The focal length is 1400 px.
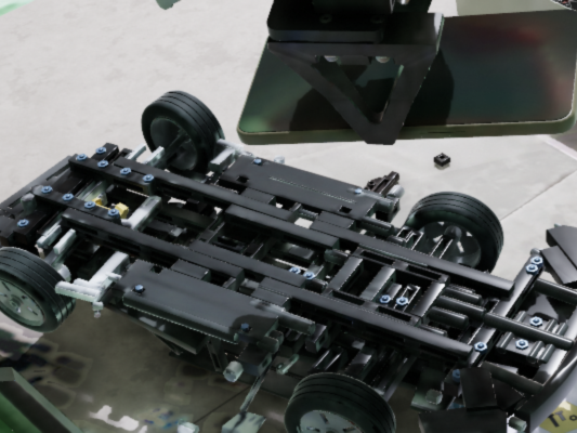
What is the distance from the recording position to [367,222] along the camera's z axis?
0.727 meters

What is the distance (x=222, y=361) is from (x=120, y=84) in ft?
1.054

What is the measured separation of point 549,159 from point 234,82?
24.1 cm

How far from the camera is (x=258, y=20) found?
1065 millimetres

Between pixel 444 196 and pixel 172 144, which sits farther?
pixel 172 144

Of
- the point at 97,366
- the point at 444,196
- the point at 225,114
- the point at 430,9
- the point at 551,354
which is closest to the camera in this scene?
the point at 551,354

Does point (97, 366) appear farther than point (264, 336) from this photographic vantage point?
Yes

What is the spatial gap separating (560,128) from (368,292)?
146mm

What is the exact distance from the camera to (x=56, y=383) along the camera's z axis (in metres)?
0.775

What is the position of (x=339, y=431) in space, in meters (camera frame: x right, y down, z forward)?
(0.024, 0.100, 0.648)

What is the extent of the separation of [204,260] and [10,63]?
0.402 meters

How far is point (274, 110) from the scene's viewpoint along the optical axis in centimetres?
63.3

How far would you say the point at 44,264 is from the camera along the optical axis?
731 millimetres

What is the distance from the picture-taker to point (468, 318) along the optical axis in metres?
0.667

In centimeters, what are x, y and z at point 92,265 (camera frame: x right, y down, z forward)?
(-10.7, 2.7, 76.1)

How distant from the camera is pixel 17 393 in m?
1.084

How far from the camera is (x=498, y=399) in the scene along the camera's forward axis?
0.624 metres
